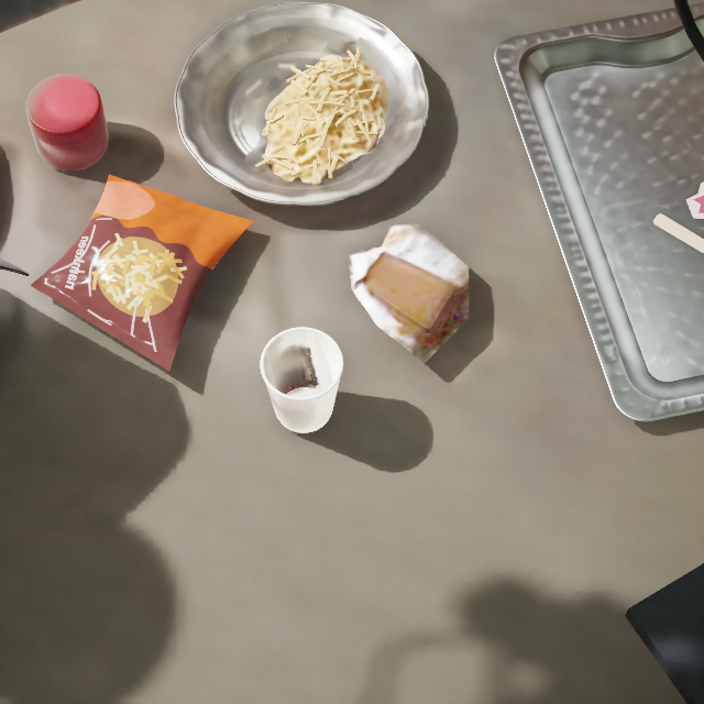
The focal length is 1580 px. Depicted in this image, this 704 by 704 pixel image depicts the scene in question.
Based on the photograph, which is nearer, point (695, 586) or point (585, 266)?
point (695, 586)

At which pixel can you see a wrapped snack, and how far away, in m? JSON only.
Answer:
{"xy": [408, 305], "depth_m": 1.049}

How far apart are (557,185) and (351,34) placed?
0.20m

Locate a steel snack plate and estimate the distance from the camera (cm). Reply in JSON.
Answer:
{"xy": [298, 36], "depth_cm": 118.2}

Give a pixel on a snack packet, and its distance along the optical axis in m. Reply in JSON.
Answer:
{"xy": [136, 266], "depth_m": 1.055}

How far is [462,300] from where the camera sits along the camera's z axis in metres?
1.06

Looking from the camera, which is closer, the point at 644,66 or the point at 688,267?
the point at 688,267

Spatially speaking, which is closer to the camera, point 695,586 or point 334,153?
point 695,586

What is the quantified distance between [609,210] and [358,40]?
0.749 feet

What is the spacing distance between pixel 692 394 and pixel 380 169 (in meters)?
0.27

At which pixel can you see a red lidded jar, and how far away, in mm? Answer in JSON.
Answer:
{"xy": [52, 156], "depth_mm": 1117}

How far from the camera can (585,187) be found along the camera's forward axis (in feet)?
3.71

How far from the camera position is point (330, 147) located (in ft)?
3.71

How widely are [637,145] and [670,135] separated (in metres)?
0.03

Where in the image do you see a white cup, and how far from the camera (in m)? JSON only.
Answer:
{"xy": [309, 354], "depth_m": 1.021}

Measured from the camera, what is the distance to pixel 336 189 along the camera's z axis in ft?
3.61

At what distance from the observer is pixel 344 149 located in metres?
1.13

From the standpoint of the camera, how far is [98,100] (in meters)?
1.10

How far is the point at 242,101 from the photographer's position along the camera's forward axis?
1165 millimetres

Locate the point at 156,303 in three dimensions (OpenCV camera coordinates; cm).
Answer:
(-13.0, -3.3, 104.7)

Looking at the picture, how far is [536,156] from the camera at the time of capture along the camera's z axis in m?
1.13

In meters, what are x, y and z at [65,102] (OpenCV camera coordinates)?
(-0.200, -0.174, 1.102)
